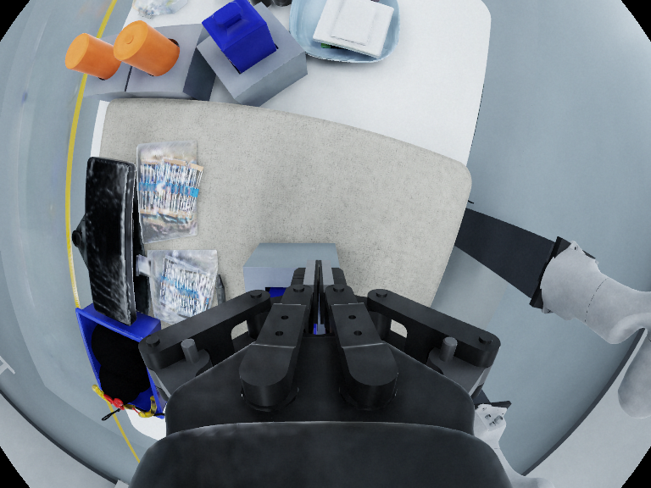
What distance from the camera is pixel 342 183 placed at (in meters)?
0.287

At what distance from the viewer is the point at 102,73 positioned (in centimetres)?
19.2

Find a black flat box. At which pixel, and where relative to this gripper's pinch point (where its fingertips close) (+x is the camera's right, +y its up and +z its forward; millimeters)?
(128, 280), offset (-244, -25, 113)

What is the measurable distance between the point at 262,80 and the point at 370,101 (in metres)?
0.145

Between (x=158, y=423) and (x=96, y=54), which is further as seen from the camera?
(x=158, y=423)

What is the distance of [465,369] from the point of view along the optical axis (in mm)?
71

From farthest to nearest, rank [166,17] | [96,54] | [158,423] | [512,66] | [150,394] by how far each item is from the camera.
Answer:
1. [512,66]
2. [158,423]
3. [150,394]
4. [166,17]
5. [96,54]

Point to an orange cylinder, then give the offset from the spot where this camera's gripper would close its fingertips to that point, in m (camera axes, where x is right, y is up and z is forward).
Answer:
(164, 53), offset (-0.165, 0.219, 0.035)

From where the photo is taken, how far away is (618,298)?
25.1cm

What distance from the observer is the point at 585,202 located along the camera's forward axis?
1.063m

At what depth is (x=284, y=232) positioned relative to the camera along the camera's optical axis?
30.2 cm

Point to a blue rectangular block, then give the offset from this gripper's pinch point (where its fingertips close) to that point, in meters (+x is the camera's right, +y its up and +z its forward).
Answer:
(228, 30), offset (-0.076, 0.196, 0.003)

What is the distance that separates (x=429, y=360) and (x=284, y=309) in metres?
0.053

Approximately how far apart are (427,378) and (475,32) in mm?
467

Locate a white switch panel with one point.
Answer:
(363, 30)

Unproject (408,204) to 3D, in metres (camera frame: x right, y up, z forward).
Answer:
(0.096, 0.046, 0.296)

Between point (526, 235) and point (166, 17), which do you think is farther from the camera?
point (526, 235)

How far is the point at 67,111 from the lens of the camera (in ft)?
2.714

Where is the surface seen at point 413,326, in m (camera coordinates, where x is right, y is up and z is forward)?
(0.032, -0.030, 0.091)

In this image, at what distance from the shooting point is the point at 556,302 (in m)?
0.411

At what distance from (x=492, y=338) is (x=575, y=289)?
52.9 cm
